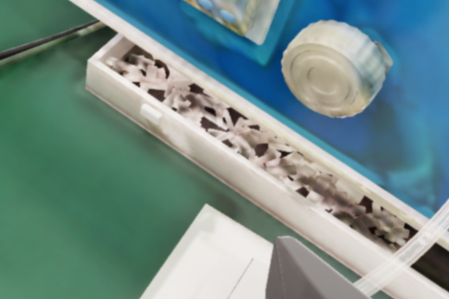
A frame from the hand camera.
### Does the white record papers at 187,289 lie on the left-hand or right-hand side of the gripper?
right

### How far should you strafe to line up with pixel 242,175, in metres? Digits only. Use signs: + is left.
-0.049

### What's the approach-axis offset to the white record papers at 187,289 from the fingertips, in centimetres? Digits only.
8.9

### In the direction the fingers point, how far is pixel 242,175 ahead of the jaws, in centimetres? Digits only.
12.4

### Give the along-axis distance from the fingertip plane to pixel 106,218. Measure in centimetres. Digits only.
11.4

